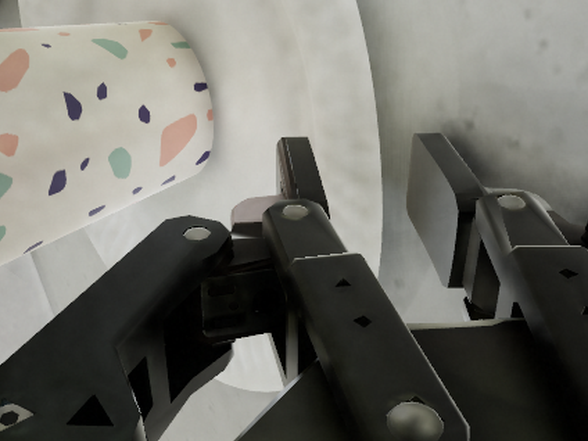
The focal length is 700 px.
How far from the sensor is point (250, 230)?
13.3cm

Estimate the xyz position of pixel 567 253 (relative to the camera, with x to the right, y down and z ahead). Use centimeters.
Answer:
(4.1, 0.5, 10.8)

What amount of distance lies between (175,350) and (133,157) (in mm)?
108

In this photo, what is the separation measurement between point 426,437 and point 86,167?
16.0cm

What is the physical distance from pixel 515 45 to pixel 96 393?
0.111m

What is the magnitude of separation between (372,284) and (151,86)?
0.146 meters

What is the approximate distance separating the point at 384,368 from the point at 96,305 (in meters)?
0.044

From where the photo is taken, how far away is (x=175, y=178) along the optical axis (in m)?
0.247

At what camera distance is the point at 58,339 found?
3.71 inches

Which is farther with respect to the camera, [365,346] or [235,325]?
[235,325]

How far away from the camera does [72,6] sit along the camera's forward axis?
0.292 meters

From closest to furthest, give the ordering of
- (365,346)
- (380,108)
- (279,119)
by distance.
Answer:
(365,346) < (380,108) < (279,119)

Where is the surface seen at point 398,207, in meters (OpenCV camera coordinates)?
(0.028, -0.004, 0.190)

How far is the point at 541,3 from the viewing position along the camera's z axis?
0.465ft

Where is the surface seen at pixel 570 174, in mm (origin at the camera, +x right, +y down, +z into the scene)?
(57, -10, 149)

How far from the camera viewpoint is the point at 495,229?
12.2 cm

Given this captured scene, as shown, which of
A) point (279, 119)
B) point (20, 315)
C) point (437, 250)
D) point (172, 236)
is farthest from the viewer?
point (20, 315)

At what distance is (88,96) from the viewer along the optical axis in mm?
207

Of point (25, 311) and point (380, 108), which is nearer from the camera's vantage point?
point (380, 108)

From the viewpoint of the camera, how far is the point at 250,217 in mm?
138

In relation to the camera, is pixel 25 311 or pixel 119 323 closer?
pixel 119 323

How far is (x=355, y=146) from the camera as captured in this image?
6.98 inches

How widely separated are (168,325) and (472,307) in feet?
0.194
